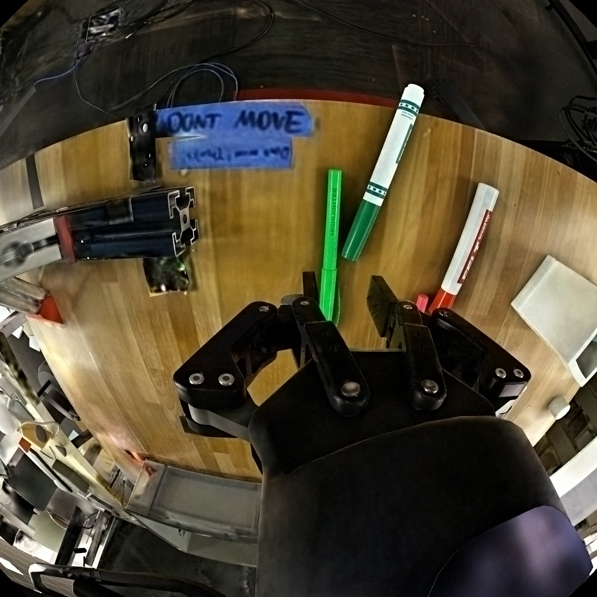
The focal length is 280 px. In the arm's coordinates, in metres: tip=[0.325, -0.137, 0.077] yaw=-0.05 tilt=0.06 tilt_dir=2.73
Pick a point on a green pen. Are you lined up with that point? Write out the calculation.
Green pen: pixel (330, 235)
Spot straight below the gripper: (335, 264)
Gap right in the picture ~ -0.006 m
Gap up in the picture ~ 0.022 m
Picture right, in the arm's axes = (cos(yaw), sin(yaw)) = (cos(-0.05), sin(-0.05)) = (0.999, -0.050)
Picture up, in the arm's axes = (-sin(yaw), cos(yaw)) = (0.050, 0.999)
Move = gap right * picture right + gap up * picture up = -0.006 * (0.999, -0.050) + 0.022 * (0.050, 0.999) = (-0.005, 0.022) m
New position = tip + move = (0.325, -0.137) + (-0.005, 0.022) = (0.320, -0.115) m
Distance to move = sqrt((-0.005)**2 + 0.022**2) = 0.023 m
Lined up (within 0.02 m)? 0.023 >= 0.02, so no
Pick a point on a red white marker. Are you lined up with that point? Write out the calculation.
Red white marker: pixel (485, 195)
Spot straight below the gripper: (335, 264)
Gap right in the picture ~ 0.109 m
Gap up in the picture ~ 0.070 m
Picture right, in the arm's axes = (cos(yaw), sin(yaw)) = (cos(-0.05), sin(-0.05)) = (0.999, -0.050)
Picture up, in the arm's axes = (-sin(yaw), cos(yaw)) = (0.050, 0.999)
Move = gap right * picture right + gap up * picture up = 0.109 * (0.999, -0.050) + 0.070 * (0.050, 0.999) = (0.112, 0.064) m
New position = tip + move = (0.325, -0.137) + (0.112, 0.064) = (0.437, -0.073) m
Distance to move = sqrt(0.112**2 + 0.064**2) = 0.129 m
Lined up (within 0.02 m)? 0.129 >= 0.02, so no
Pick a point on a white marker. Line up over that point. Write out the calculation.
White marker: pixel (407, 113)
Spot straight below the gripper: (335, 264)
Gap right in the picture ~ 0.039 m
Gap up in the picture ~ 0.116 m
Picture right, in the arm's axes = (cos(yaw), sin(yaw)) = (cos(-0.05), sin(-0.05)) = (0.999, -0.050)
Picture up, in the arm's axes = (-sin(yaw), cos(yaw)) = (0.050, 0.999)
Move = gap right * picture right + gap up * picture up = 0.039 * (0.999, -0.050) + 0.116 * (0.050, 0.999) = (0.045, 0.114) m
New position = tip + move = (0.325, -0.137) + (0.045, 0.114) = (0.370, -0.023) m
Distance to move = sqrt(0.045**2 + 0.114**2) = 0.123 m
Lined up already (within 0.02 m)? 0.123 >= 0.02, so no
